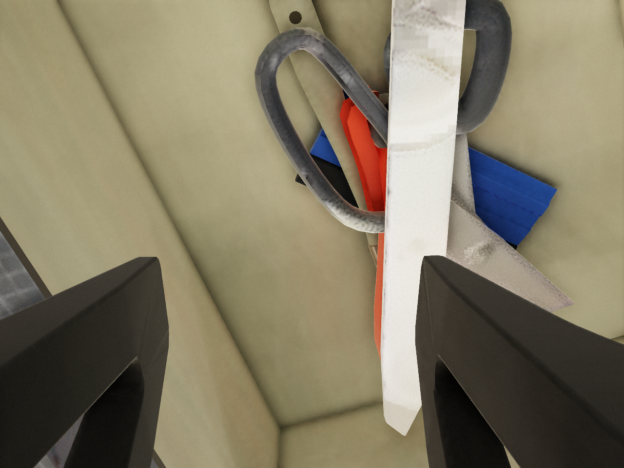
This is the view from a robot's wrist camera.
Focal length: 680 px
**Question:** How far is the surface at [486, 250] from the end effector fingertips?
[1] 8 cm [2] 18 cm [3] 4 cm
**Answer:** 2

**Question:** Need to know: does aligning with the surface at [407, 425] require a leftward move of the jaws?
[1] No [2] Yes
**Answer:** 1

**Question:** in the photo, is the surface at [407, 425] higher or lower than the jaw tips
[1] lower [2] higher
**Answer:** 1

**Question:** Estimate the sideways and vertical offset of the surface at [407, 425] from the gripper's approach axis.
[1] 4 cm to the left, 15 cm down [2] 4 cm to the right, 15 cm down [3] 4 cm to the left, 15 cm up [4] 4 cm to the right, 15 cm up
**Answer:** 2

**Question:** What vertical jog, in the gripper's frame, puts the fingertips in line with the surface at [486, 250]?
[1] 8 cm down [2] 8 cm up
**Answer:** 1

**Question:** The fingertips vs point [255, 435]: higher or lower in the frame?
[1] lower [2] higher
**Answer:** 2

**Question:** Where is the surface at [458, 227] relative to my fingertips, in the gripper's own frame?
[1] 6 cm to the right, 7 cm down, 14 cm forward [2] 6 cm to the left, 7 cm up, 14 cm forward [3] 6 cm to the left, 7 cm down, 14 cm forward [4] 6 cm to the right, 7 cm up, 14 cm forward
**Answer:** 1

